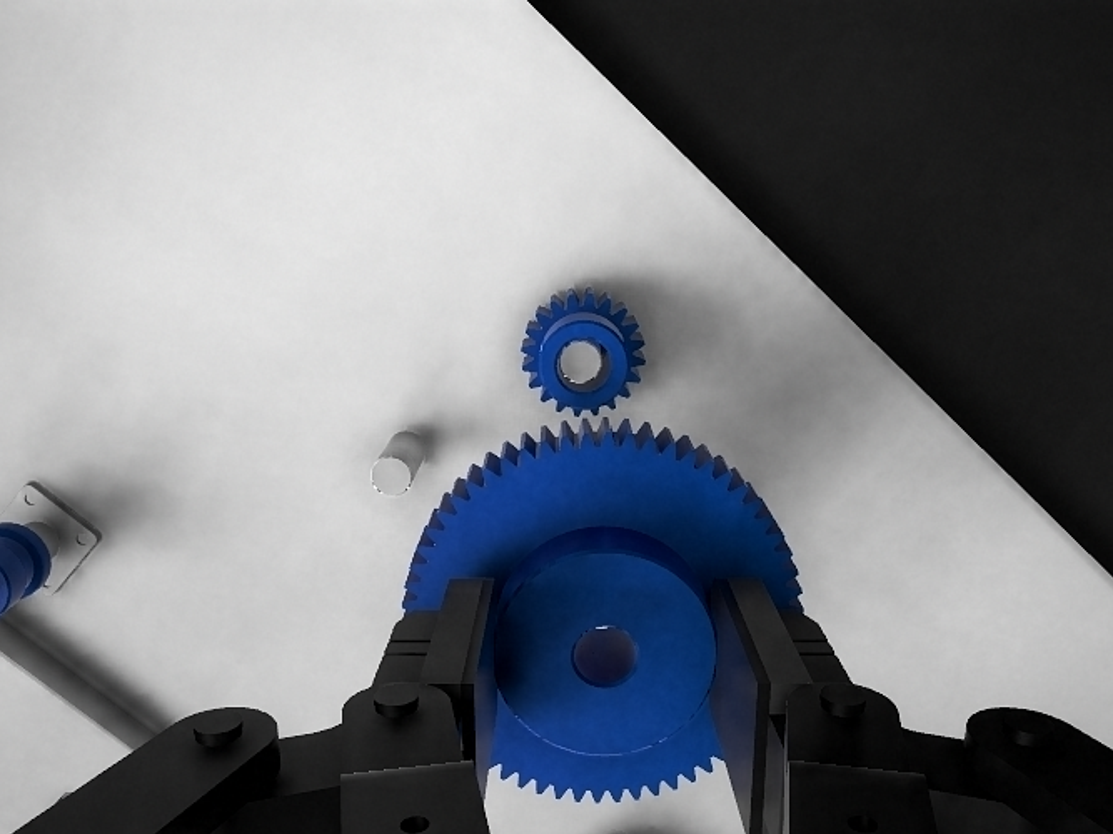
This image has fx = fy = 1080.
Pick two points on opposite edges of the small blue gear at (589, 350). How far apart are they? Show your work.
Physical size ~ 2.3 cm
Opposite edges: (524, 357), (643, 346)
Size in pixels = sqrt((643 - 524)**2 + (357 - 346)**2) = 120 px
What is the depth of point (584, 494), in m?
0.162
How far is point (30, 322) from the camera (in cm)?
20.4
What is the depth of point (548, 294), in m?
0.203
